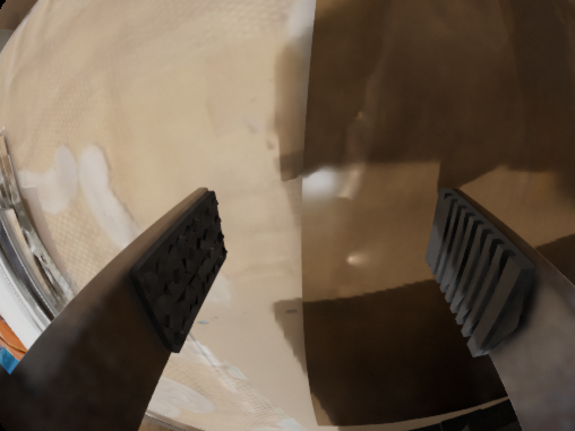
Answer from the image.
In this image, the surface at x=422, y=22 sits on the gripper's right.
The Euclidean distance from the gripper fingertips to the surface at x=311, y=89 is two inches.
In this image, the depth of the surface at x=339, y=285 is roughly five inches.
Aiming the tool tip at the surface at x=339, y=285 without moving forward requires zero inches to the right and two inches down.
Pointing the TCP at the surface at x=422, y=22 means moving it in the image up.
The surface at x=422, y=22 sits three inches from the camera.
